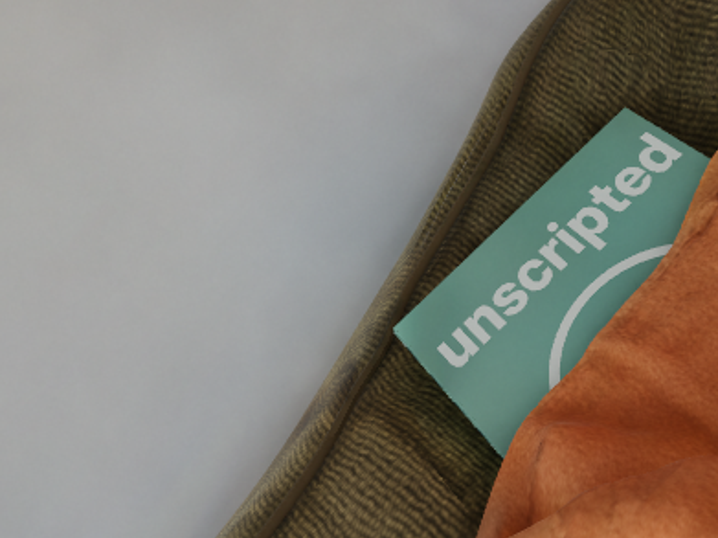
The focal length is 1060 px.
Give me the depth of the spot at pixel x=676, y=101. Reply in plain English.
Answer:
From where the picture was taken, the spot at pixel x=676, y=101 is about 51.7 centimeters away.
How far into the scene is the spot at pixel x=412, y=294, counting from the camera? Reply in plain English.
Answer:
Judging by eye, the spot at pixel x=412, y=294 is 55.3 centimeters from the camera.
From the camera, how far is the spot at pixel x=551, y=243? Reply in plain English.
Answer:
The range from the camera to the spot at pixel x=551, y=243 is 48.9 centimeters.
